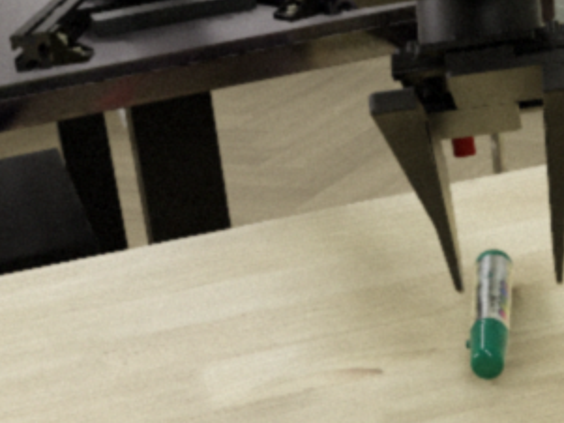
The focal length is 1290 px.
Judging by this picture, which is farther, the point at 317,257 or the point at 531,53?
the point at 317,257

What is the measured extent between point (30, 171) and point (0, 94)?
99.2cm

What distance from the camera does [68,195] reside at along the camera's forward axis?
5.984 feet

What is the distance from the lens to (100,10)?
3.670ft

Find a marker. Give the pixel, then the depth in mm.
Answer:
[488, 296], 627 mm

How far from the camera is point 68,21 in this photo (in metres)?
1.081

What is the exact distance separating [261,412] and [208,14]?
590 millimetres

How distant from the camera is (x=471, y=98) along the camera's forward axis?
1.954ft

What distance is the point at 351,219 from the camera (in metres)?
0.809

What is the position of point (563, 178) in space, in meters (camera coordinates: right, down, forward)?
(0.127, -0.015, 0.595)

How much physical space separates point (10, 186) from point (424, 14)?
1380 millimetres

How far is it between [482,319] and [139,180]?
1.934 feet

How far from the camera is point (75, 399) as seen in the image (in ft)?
2.028

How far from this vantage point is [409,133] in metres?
0.585

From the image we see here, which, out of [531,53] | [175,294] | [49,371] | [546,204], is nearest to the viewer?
[531,53]

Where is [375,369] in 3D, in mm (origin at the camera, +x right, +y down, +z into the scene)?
(44, 75, 610)

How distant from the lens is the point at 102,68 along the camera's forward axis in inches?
39.39
